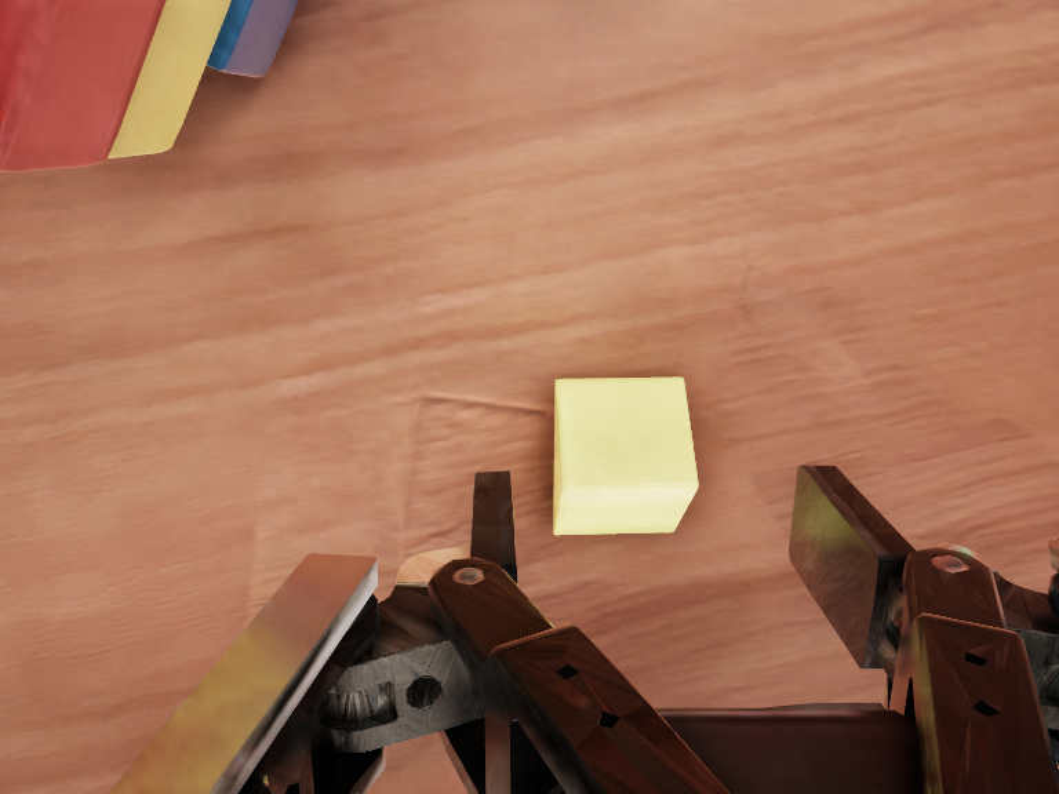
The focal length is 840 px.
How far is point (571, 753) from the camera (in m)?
0.083
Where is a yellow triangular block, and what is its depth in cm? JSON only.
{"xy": [647, 426], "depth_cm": 18.7}
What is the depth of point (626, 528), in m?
0.202
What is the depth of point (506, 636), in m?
0.107
